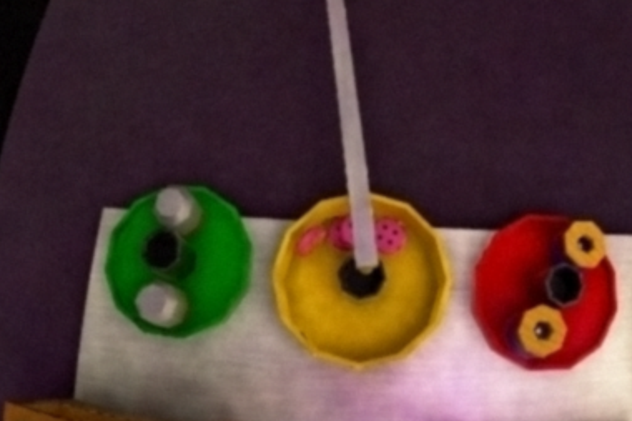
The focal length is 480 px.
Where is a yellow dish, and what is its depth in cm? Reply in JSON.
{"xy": [340, 307], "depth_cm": 21.4}
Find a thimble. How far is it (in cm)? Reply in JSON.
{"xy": [157, 295], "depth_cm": 19.6}
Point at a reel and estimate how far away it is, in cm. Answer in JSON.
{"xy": [549, 340], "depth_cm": 18.3}
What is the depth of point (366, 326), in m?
0.210
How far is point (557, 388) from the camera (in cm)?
19.8
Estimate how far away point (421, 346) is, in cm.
20.9
